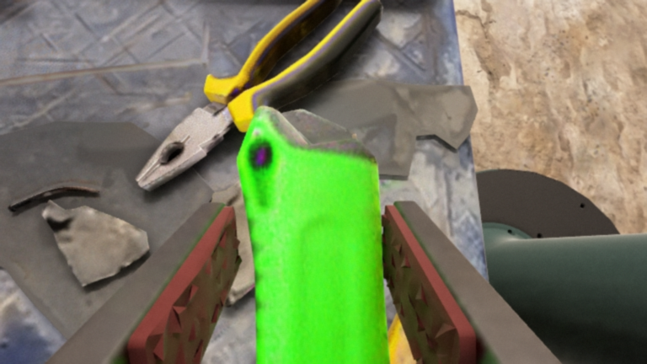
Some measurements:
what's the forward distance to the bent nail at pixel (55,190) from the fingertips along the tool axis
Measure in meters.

0.103 m ahead.

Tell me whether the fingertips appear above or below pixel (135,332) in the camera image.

In the camera image, the fingertips are above pixel (135,332).

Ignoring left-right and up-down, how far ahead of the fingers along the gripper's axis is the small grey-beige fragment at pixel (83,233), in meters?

Roughly 0.090 m ahead of the tips.

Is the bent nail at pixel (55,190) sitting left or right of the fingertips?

Should be left.

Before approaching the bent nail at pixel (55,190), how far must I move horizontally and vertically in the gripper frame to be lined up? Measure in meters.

The in-plane displacement from the gripper axis to the bent nail at pixel (55,190) amounts to 0.149 m to the left and 0.024 m down.

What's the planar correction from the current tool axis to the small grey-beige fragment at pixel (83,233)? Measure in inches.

You'd move 5.1 in to the left and 1.8 in down.

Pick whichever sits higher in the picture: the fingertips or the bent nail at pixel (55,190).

In the picture, the bent nail at pixel (55,190) appears higher than the fingertips.

